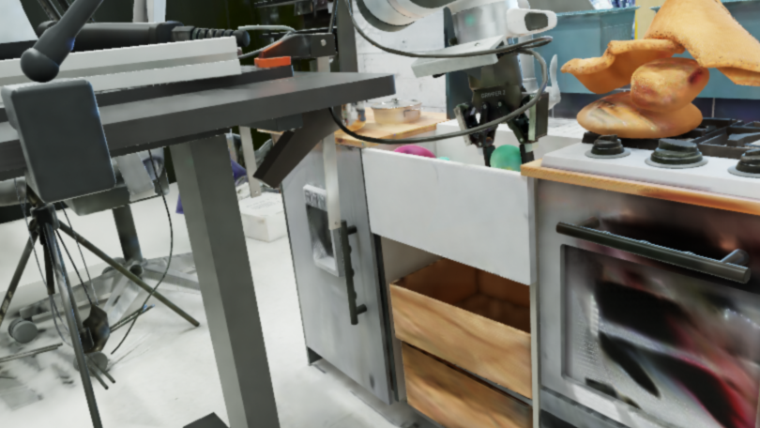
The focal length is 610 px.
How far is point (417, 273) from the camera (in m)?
1.105
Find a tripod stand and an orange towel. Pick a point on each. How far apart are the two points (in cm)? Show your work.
Tripod stand: pixel (91, 335), depth ≈ 142.8 cm
Orange towel: pixel (714, 44), depth ≈ 60.1 cm
Gap in the image plane ≈ 109.7 cm
Depth gap = 142.8 − 60.1 = 82.7 cm
Straight-line distance = √(gap in the image plane² + depth gap²) = √(109.7² + 82.7²) = 137.4 cm
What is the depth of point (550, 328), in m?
0.816
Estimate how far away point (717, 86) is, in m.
0.782
